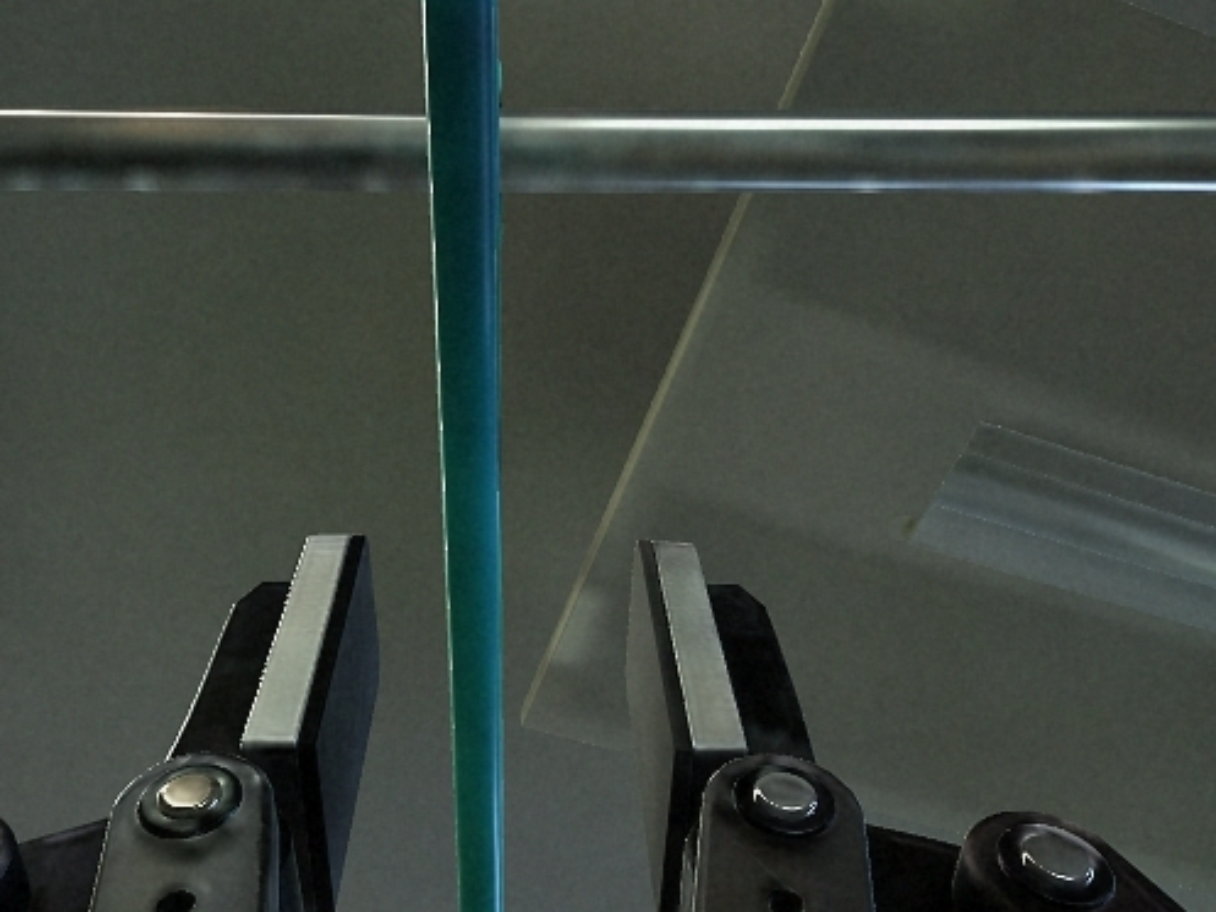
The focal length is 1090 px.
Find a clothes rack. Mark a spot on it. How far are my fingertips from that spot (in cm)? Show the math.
Where the fingertips would meet: at (498, 599), depth ≈ 12.8 cm
Clothes rack: at (1072, 145), depth ≈ 33.7 cm
Ahead = object depth - fingertip depth = 33.7 - 12.8 = 20.9 cm
Right of the fingertips ≈ 17.4 cm
Down from the fingertips ≈ -12.7 cm
Total distance = √(ahead² + right² + down²) = √(20.9² + 17.4² + (-12.7)²) = 30.0 cm
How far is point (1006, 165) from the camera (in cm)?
33.9
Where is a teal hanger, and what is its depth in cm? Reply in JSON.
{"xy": [475, 206], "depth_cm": 14.6}
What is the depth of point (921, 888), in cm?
8.3
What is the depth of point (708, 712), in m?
0.094
